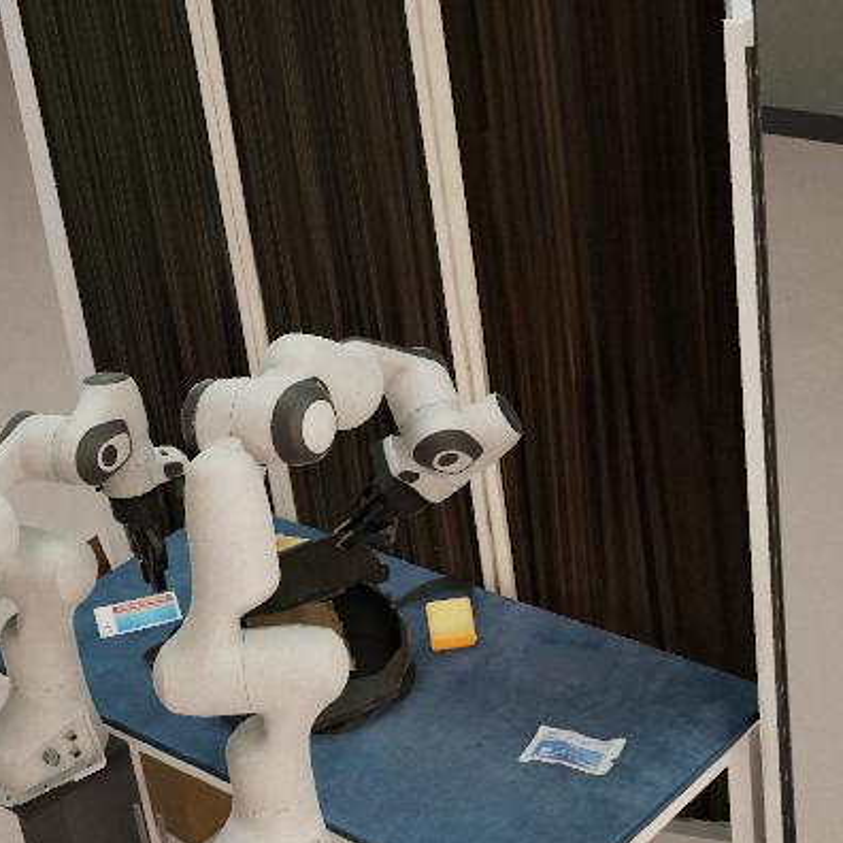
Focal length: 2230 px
Straight-line distance, the yellow block at column 448, row 631 to the picture card at column 107, row 618: sixty centimetres.
The true width of the yellow block at column 448, row 631 is seven centimetres.
The z-distance from the camera to the yellow block at column 448, row 631 is three hundred forty-nine centimetres.
